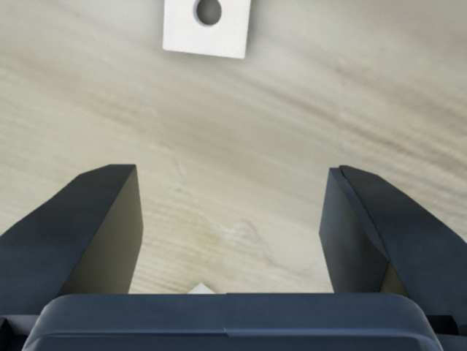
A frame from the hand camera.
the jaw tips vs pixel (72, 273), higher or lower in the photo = higher
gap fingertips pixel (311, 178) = 3.2 in
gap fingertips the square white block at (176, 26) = 2.7 in
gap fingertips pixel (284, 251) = 3.9 in
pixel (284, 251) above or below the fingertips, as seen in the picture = below
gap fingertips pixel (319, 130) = 3.1 in
